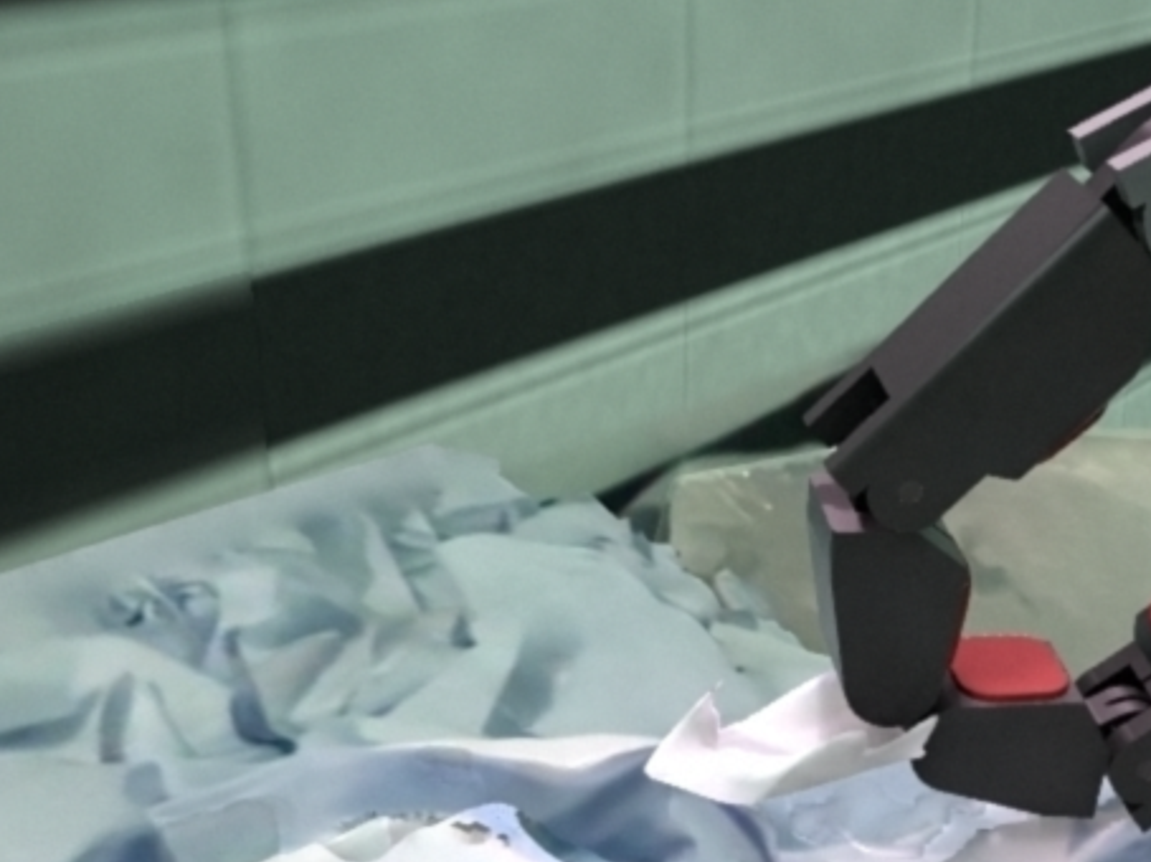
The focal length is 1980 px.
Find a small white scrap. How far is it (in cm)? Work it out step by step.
Pixel: (769, 764)
Opposite edges: (656, 750), (935, 724)
Size in pixels = sqrt((935 - 656)**2 + (750 - 724)**2) = 280 px
Physical size ~ 7.0 cm
Depth = focal length * physical size / size in pixels = 1980 * 7.0 / 280 = 49.5 cm
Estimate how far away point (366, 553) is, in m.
0.680
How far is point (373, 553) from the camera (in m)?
0.683
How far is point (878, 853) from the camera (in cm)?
59.3
